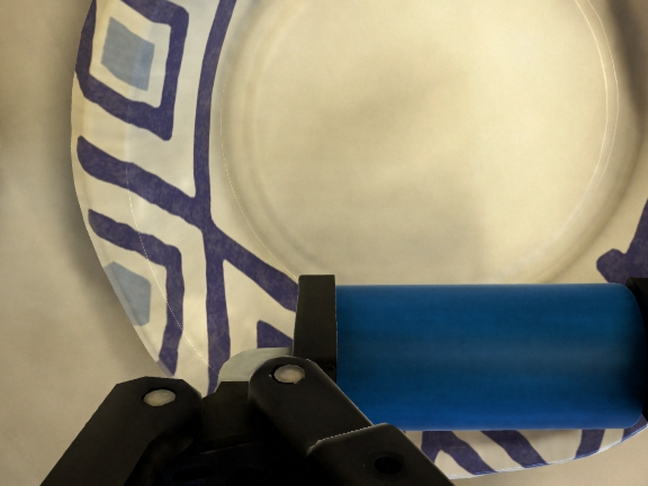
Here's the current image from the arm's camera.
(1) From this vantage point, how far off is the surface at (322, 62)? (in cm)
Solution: It's about 18.6 cm away.
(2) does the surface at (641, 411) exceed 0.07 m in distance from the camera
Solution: Yes
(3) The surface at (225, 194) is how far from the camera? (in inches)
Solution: That's 7.7 in.
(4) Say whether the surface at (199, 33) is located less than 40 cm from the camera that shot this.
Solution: Yes
